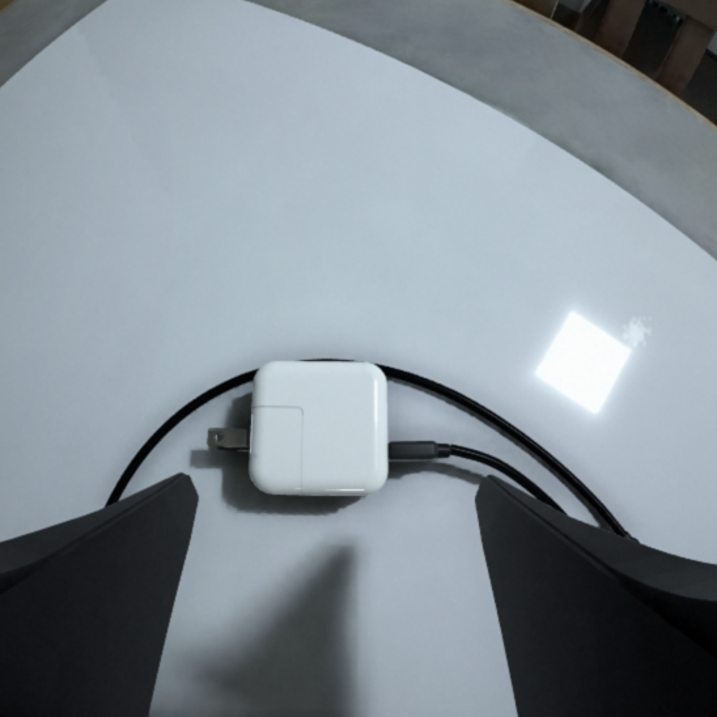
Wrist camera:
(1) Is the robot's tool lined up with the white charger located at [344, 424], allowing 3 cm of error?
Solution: yes
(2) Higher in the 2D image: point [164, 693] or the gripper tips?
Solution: the gripper tips
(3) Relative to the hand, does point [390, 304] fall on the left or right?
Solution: right
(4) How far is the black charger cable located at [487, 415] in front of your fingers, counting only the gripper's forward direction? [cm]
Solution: 5.3
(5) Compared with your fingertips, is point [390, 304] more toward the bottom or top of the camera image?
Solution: top
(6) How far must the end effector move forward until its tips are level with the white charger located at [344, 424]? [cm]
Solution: 3.5
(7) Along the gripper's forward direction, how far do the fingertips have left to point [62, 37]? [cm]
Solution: 27.4
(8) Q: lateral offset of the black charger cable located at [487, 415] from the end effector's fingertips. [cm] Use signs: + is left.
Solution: -5.6
